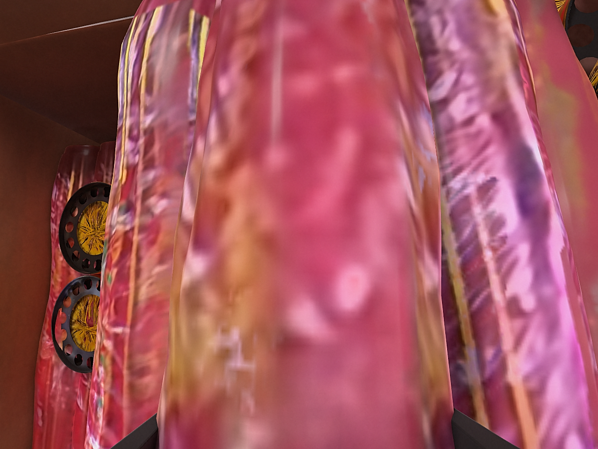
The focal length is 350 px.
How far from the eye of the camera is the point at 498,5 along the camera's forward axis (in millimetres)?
220

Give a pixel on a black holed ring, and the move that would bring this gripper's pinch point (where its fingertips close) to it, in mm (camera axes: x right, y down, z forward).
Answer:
(67, 361), offset (-410, 185, 512)

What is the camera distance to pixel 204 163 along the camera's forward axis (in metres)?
0.089

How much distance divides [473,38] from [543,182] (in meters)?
0.097

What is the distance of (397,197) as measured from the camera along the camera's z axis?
0.255 ft

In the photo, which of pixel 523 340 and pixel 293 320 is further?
pixel 523 340

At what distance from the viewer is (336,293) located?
0.235 feet

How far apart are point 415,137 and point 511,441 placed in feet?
0.422

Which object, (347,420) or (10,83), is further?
(10,83)

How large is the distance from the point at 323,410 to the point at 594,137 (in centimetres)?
21.7

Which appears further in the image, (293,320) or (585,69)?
(585,69)

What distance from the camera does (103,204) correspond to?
651mm

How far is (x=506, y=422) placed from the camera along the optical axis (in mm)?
138

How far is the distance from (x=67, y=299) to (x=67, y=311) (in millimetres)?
25

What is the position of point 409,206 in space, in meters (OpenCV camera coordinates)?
(0.025, -0.004, 0.079)

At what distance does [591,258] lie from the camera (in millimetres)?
166

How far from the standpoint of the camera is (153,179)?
312 millimetres

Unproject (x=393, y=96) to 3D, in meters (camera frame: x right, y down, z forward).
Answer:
(0.022, -0.030, 0.082)
